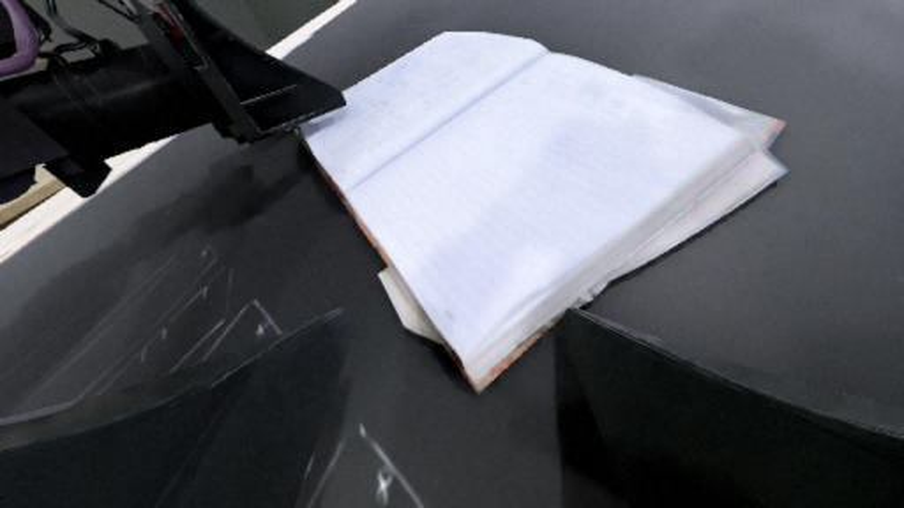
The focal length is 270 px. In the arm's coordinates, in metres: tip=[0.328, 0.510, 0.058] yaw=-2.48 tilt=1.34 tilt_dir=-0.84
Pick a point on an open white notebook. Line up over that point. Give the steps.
Open white notebook: pixel (602, 180)
Going straight down, the gripper lands at: (465, 317)
Offset right in the image: about 0.074 m
Offset up in the image: about 0.065 m
Image right, in the arm's axes = (cos(yaw), sin(yaw)) = (cos(-2.48), sin(-2.48)) = (-0.789, -0.614)
Image up, in the arm's axes = (-sin(yaw), cos(yaw)) = (0.614, -0.789)
Move = offset right * image right + offset up * image up = 0.074 * (-0.789, -0.614) + 0.065 * (0.614, -0.789) = (-0.018, -0.097) m
Goal = tip + move = (0.328, 0.510) + (-0.018, -0.097) = (0.310, 0.413) m
Distance to move = sqrt((-0.018)^2 + (-0.097)^2) = 0.099 m
Lined up to begin with (within 0.02 m)? 0.099 >= 0.02, so no
